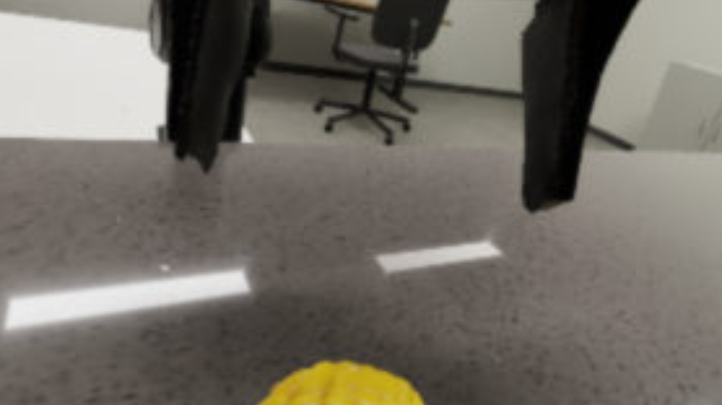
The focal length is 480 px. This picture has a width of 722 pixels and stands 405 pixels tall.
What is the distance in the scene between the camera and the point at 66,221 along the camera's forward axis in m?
0.217

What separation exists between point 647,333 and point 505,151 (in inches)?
9.03

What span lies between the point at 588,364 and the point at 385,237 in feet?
0.354

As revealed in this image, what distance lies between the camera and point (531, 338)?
0.195 m

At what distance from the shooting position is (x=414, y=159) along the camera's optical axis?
1.159 feet

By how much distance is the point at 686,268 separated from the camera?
27.3cm

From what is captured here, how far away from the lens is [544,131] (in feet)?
0.421

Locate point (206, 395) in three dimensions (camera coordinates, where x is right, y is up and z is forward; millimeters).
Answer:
(-40, -53, 153)

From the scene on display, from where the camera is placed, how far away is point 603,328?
0.208 m

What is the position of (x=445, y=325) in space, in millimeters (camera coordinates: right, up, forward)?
(38, -47, 195)

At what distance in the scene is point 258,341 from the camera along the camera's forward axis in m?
0.174

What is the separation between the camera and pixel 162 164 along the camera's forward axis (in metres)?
0.276

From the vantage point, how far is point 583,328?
0.206 metres

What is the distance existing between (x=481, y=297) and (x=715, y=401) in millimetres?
98

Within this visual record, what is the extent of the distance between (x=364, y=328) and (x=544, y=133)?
0.100 meters

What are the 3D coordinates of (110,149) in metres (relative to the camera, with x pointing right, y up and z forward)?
(-0.128, 0.032, 0.282)
